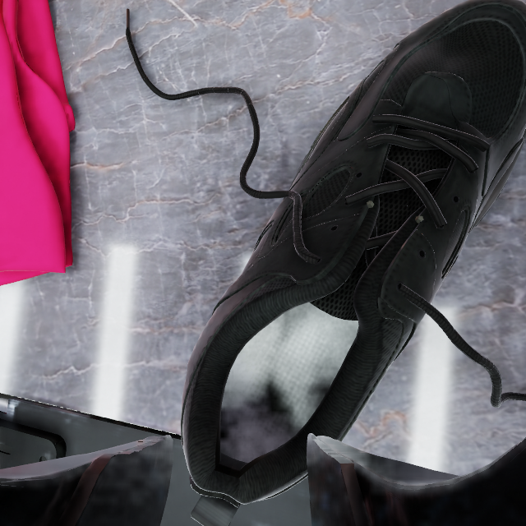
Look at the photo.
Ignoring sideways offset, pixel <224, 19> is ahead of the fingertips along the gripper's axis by 0.24m.
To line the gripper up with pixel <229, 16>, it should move 0.02m to the left and 0.14m up.
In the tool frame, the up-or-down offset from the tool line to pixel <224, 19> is 0.14m up.
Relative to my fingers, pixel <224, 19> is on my left.
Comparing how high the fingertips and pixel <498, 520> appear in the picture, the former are higher.
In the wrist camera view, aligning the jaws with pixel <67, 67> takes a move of 0.15m to the left and 0.11m up.
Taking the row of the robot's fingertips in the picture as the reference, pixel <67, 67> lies above it.
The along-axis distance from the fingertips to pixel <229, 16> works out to 0.24m.
